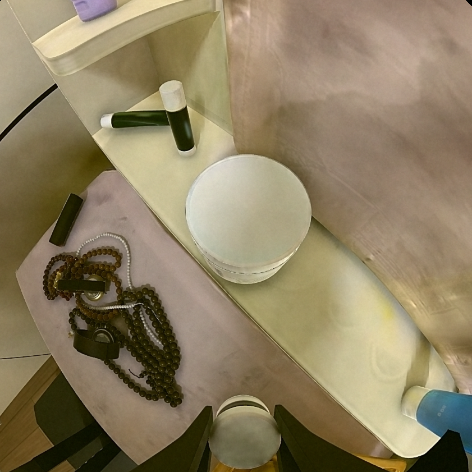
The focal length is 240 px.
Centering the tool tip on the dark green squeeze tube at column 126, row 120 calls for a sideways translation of 10.9 cm left.
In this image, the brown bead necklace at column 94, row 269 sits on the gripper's left.
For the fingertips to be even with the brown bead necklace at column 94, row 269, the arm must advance 15.8 cm.
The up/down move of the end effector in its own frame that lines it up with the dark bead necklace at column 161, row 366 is 5.4 cm down.
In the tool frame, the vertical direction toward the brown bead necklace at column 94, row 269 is up.
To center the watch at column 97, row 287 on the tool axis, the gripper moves 15.7 cm left and 2.6 cm up.
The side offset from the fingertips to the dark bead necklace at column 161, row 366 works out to 8.1 cm left.
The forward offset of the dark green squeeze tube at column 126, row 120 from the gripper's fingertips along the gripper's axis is 11.3 cm.
